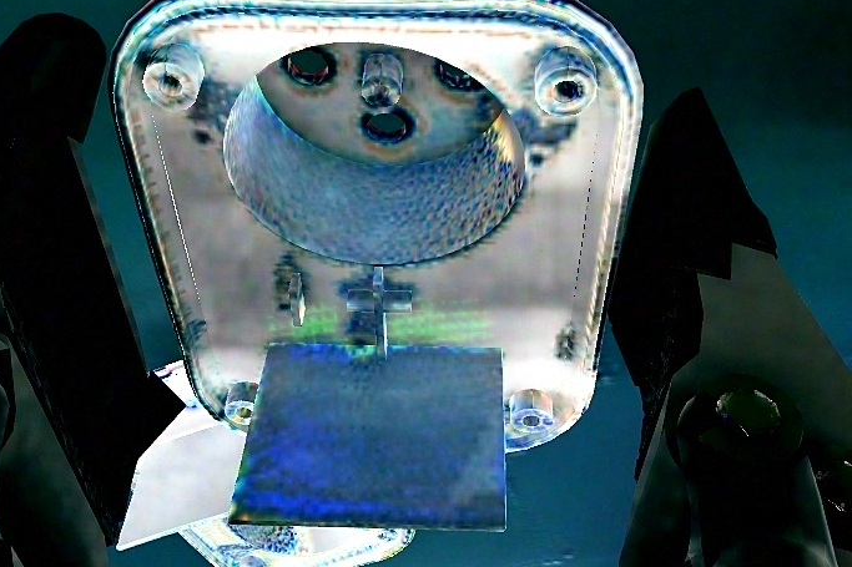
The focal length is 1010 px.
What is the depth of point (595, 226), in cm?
11.7
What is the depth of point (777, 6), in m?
0.172
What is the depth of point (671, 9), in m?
0.174
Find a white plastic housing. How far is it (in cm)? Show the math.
Position in the image: (499, 176)
Endpoints: (140, 222), (622, 234)
Apparent size = sqrt((622 - 140)^2 + (234 - 222)^2) = 482 px
True size ≈ 5.6 cm
Depth = focal length * true size / apparent size = 1010 * 5.6 / 482 = 11.7 cm
